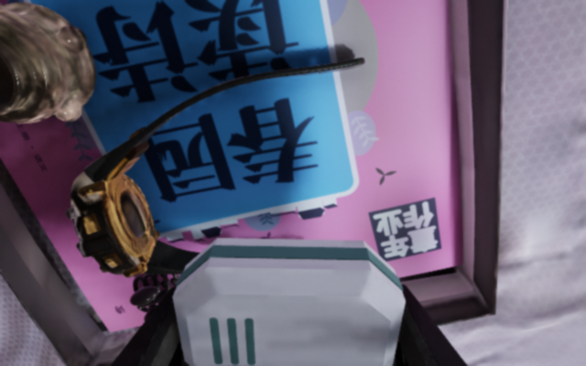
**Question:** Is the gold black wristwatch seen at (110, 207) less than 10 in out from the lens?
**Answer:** Yes

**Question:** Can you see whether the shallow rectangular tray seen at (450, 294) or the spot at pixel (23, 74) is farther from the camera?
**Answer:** shallow rectangular tray seen at (450, 294)

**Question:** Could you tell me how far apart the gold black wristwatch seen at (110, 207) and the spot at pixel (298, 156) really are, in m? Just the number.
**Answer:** 0.084

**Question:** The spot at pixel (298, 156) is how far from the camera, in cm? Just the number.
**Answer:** 17.3

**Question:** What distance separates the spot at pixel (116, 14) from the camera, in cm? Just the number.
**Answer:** 14.4

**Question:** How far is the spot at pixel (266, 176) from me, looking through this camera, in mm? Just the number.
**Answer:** 178

